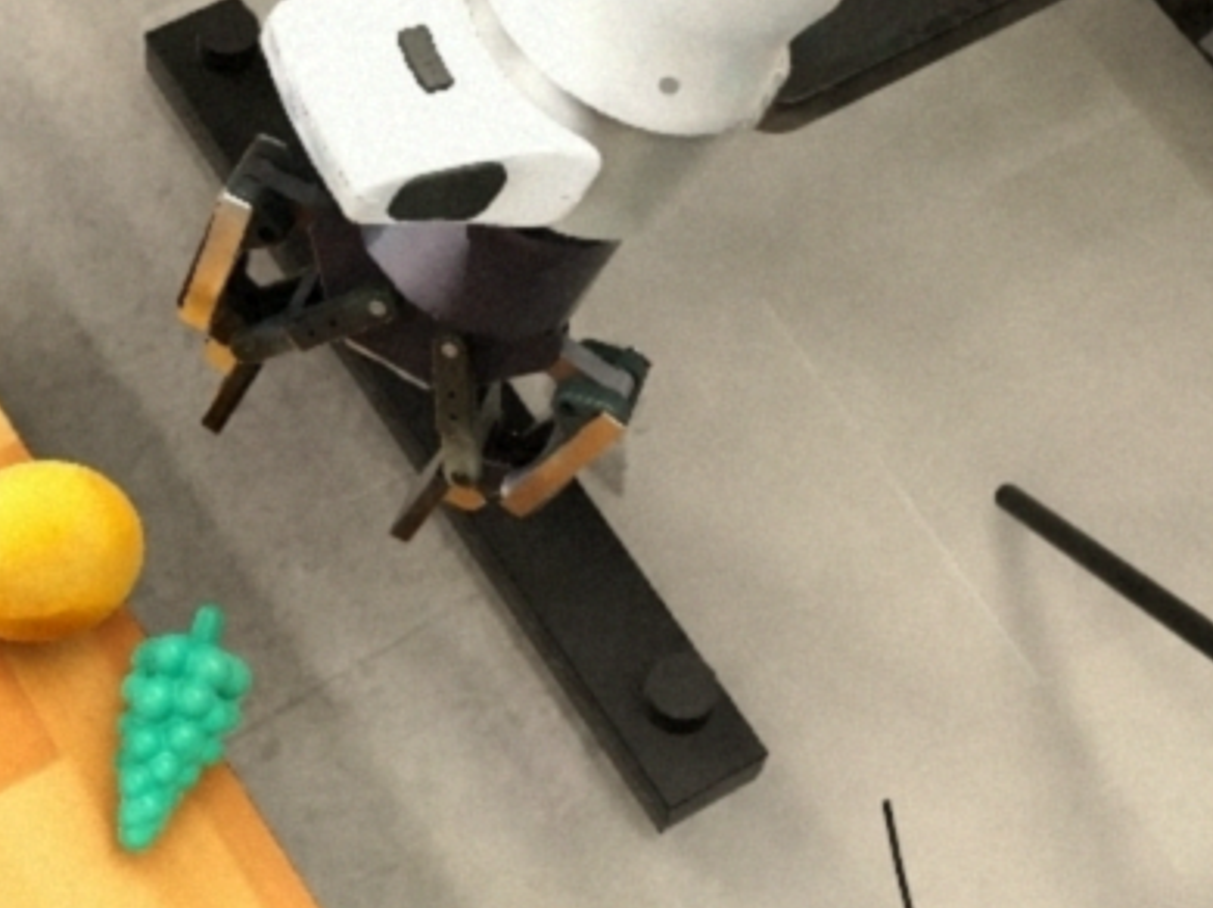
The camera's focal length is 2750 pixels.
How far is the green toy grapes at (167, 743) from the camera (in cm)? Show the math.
Real size ≈ 8.6 cm
Edges: (135, 851), (210, 606)
Size in the image = √((210 - 135)² + (851 - 606)²) = 256 px
Depth = focal length · real size / size in the image = 2750 · 8.6 / 256 = 92.4 cm
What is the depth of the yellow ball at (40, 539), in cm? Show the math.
Real size ≈ 6.2 cm
Edges: (40, 460), (40, 640)
Size in the image = 640 - 460 = 180 px
Depth = focal length · real size / size in the image = 2750 · 6.2 / 180 = 94.7 cm
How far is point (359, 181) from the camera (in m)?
0.701
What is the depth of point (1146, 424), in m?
1.710
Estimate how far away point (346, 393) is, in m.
1.684
